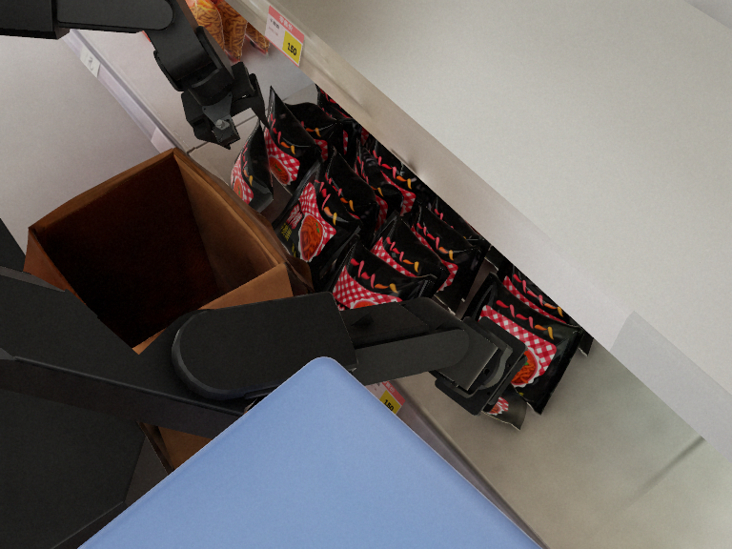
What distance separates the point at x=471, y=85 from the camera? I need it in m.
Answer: Around 0.942 m
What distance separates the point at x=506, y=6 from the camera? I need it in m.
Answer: Around 1.010 m
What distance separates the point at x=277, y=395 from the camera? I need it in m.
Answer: Around 0.689 m
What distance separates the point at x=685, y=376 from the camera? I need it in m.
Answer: Around 0.741 m
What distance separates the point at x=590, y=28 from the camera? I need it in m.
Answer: Around 0.978 m
